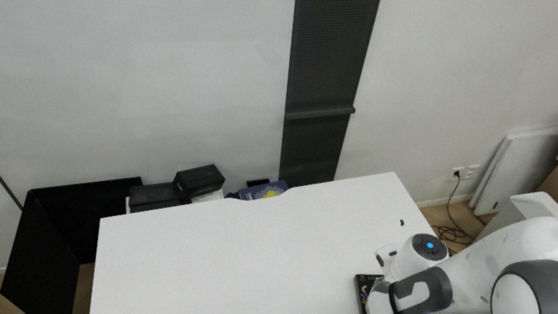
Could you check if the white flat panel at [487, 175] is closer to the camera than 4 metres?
yes
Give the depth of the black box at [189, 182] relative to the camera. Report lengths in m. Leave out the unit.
1.46
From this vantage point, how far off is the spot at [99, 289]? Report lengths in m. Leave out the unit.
1.09
